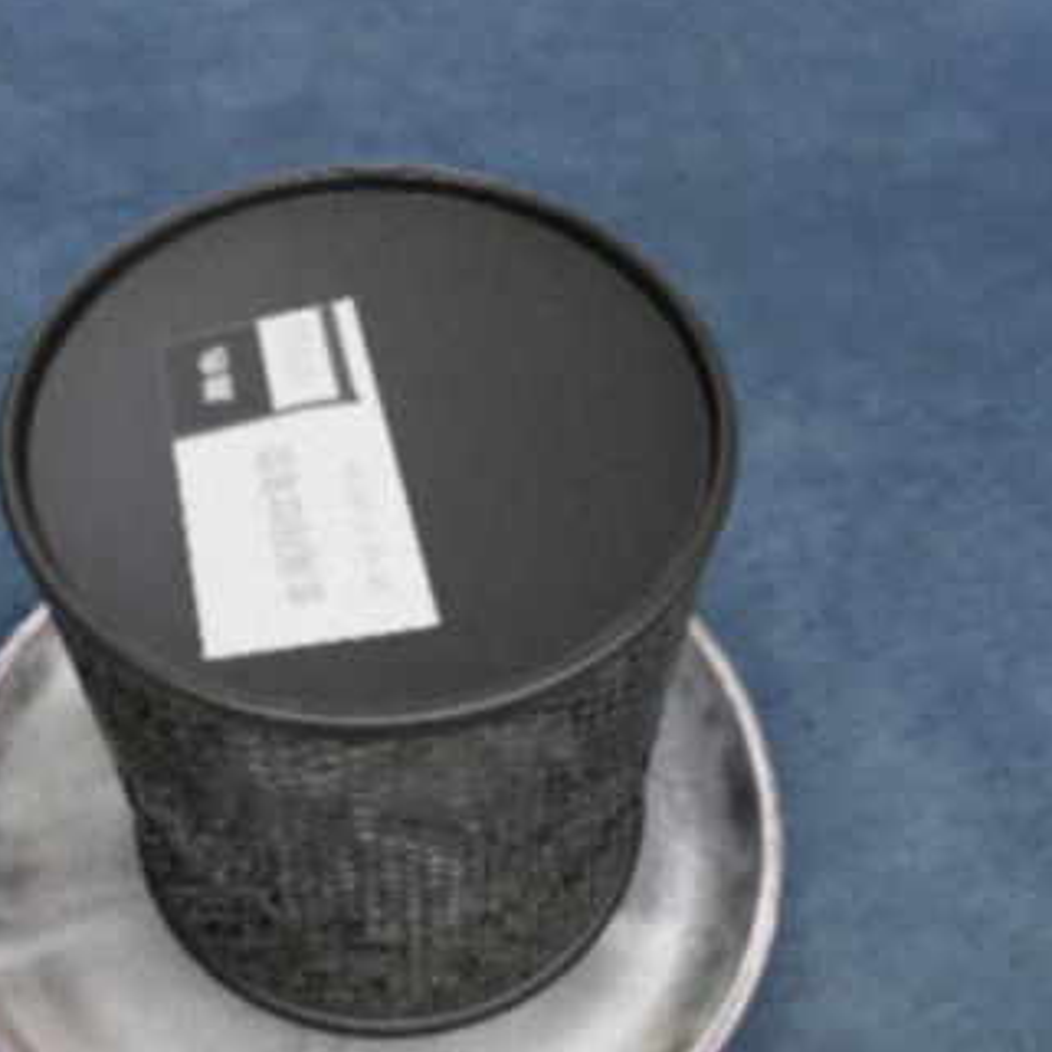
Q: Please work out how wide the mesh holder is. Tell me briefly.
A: Around 7.7cm across.
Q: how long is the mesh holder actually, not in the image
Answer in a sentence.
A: I'd guess 12.3cm.
